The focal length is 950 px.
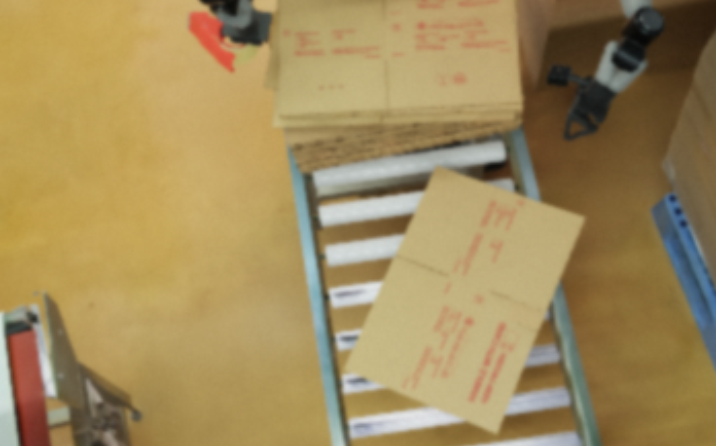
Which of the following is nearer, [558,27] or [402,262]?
[402,262]

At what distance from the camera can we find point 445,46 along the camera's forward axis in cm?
217.7

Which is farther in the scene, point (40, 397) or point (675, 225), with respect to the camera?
point (675, 225)

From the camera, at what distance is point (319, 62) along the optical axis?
2.181m

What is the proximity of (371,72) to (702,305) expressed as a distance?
1.362 m

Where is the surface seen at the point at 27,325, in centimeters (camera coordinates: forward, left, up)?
(222.1, 78.0, -24.3)

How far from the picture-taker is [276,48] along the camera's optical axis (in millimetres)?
2219

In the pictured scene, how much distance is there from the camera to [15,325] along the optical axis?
2.213m

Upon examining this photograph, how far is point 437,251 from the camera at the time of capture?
7.134 ft

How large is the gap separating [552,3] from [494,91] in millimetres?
785

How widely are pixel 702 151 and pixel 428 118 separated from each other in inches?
33.72

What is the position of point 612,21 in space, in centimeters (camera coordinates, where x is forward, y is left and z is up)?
(290.4, -75.3, 59.4)

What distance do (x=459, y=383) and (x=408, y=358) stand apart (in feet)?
0.409

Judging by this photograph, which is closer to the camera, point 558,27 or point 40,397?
point 40,397

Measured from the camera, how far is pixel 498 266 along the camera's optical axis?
7.045ft

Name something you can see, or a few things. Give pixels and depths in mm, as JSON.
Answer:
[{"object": "flat brown cardboard box", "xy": [365, 70], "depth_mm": 2164}]

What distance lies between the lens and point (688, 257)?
2.840 metres

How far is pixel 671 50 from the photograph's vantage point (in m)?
3.124
